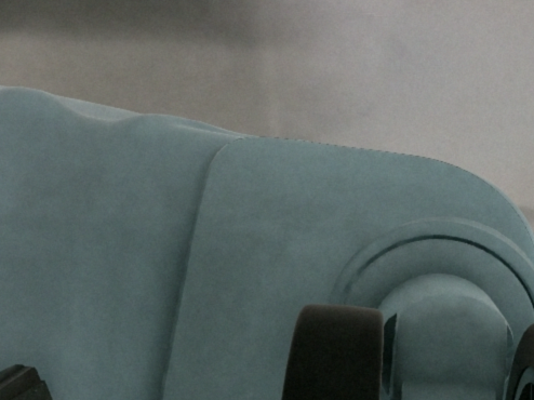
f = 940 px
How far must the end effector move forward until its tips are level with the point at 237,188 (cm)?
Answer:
Approximately 4.2 cm.
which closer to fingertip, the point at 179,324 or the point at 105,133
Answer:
The point at 179,324.
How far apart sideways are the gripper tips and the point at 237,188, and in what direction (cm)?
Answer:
Left by 2.1 cm.
